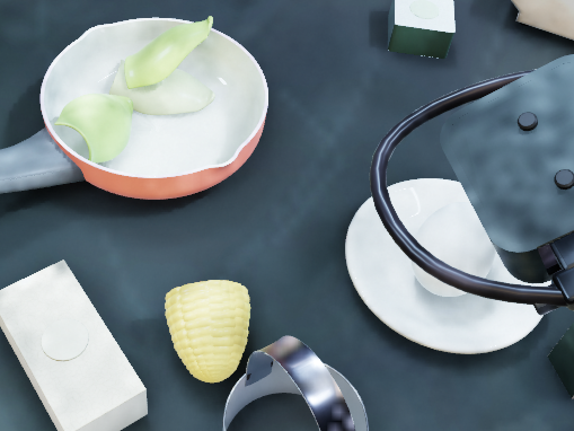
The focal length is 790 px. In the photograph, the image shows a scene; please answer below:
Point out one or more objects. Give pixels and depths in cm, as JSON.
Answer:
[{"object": "green white block", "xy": [433, 16], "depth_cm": 47.9}, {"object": "metal biscuit cutter", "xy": [265, 368], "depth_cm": 31.8}, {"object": "pale vegetable leaf", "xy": [193, 93], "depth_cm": 43.1}]

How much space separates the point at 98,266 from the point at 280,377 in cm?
10.4

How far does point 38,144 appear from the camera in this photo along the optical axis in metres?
0.376

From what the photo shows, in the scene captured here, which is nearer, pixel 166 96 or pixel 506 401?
pixel 506 401

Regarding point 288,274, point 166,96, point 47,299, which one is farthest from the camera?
point 166,96

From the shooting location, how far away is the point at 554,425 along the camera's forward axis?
0.351m

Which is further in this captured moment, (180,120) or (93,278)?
(180,120)

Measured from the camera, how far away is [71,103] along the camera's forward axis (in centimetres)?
39.4

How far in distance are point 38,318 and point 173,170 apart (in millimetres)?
112

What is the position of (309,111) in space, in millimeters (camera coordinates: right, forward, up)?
(13, 450, 60)

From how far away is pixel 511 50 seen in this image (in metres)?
0.501

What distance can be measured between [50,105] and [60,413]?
0.552 feet

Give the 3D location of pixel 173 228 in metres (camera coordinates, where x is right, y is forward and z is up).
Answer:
(-0.056, 0.391, -0.006)

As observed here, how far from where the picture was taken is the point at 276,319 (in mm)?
367

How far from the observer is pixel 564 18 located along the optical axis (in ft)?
1.626

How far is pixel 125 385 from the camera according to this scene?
31.5 centimetres

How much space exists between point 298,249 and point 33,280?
0.414 feet

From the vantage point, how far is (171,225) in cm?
39.3
